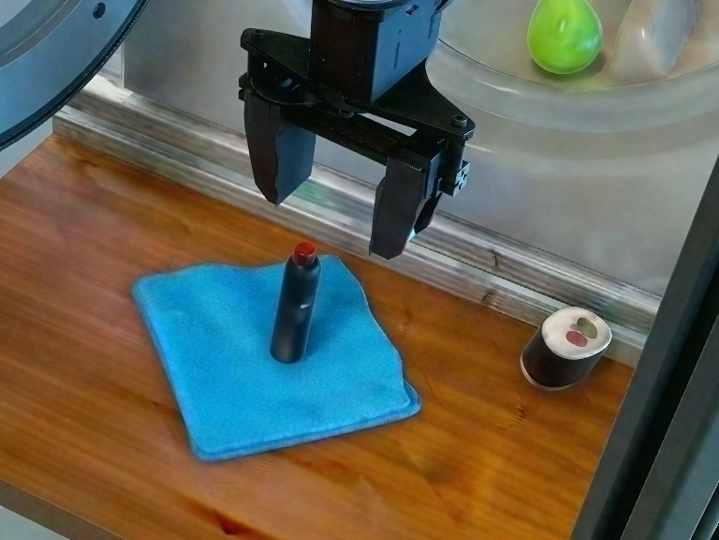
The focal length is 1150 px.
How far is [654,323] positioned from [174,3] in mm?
429

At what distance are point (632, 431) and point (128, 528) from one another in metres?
0.317

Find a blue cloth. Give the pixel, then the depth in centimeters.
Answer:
(227, 405), 50.0 centimeters

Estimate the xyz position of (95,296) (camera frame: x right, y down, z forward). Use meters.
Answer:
(-0.125, 0.013, 0.545)

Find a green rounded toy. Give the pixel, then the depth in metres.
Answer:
(578, 38), 0.529 metres

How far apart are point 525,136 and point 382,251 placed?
12.5 cm

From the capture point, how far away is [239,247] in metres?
0.586

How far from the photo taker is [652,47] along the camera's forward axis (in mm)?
527

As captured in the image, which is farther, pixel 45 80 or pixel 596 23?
pixel 596 23

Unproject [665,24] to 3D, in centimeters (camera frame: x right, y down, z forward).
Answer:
(14.2, -11.4, 53.6)

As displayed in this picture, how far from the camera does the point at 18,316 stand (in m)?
0.529

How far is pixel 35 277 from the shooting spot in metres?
0.549

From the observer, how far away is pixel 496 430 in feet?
1.708

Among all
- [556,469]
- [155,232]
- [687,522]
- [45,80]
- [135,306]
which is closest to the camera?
[687,522]

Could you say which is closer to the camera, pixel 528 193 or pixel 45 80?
pixel 45 80

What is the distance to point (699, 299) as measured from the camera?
0.523 feet

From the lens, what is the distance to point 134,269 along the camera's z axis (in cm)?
56.2

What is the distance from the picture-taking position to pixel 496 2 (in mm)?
594

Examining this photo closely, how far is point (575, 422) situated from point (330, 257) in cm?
14.5
